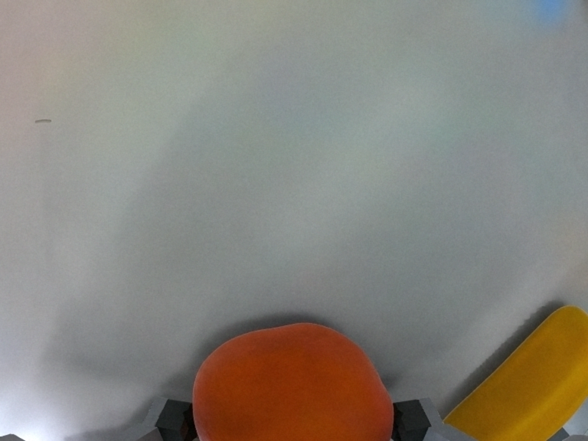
the spot at pixel 487,130 distance to camera: 9.5cm
the spot at pixel 230,214 distance to camera: 10.1cm
the spot at pixel 521,138 distance to camera: 9.5cm
the spot at pixel 197,48 distance to camera: 8.9cm
the spot at pixel 554,178 distance to camera: 9.8cm
the spot at pixel 97,167 distance to camera: 9.7cm
camera-to-spot at pixel 223,194 distance: 9.9cm
